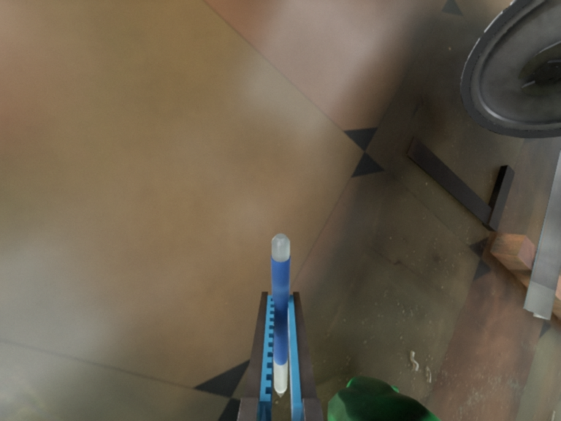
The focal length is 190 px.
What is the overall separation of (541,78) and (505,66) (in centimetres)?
4.8

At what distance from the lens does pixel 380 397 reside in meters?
0.191

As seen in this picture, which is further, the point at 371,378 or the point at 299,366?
the point at 371,378

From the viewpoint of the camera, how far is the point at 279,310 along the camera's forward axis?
105 millimetres

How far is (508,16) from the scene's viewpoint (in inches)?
7.83

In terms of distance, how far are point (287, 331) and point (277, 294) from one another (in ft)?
0.109

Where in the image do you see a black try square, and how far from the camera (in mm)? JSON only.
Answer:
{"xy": [421, 157], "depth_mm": 269}

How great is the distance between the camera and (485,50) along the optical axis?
0.224 meters

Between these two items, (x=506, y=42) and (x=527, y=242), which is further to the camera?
(x=527, y=242)

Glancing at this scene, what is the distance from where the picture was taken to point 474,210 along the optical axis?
311 mm

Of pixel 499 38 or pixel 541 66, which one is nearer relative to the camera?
pixel 541 66

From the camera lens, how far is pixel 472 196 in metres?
0.309

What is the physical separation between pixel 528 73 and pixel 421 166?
124mm

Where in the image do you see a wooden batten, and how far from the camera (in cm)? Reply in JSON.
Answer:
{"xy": [521, 249], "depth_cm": 31.3}

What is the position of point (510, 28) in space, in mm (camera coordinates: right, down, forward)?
(253, -200, 206)

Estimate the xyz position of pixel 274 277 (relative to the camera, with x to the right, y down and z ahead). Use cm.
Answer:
(-0.3, 3.4, 9.7)

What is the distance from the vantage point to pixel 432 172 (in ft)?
0.907

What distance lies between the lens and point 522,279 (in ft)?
1.214

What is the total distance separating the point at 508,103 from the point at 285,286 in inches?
14.19
